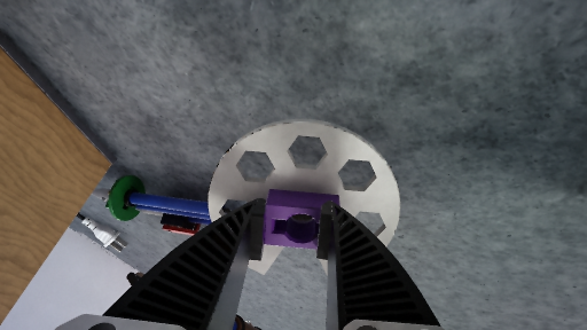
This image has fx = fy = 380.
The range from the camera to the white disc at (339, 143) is 114mm.
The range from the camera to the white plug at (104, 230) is 419mm.
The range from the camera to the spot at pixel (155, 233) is 402mm.
